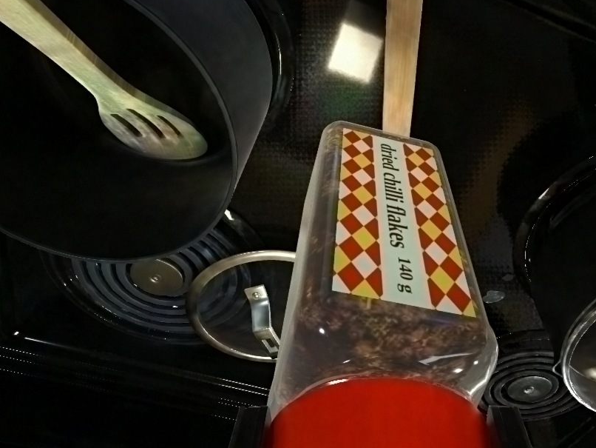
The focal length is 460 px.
wrist-cam end effector alignment to the wooden cooking utensil seen at (x=402, y=81):
2.4 centimetres to the right, 3.5 centimetres up
camera range to the slotted wooden spoon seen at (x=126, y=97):
27.8 centimetres
gripper-frame in-plane fingertip move to the slotted wooden spoon:
15.0 centimetres to the left, 3.8 centimetres up
jaw tips to the small black pot seen at (x=585, y=242) forward along the gripper's pointing direction:
22.0 centimetres
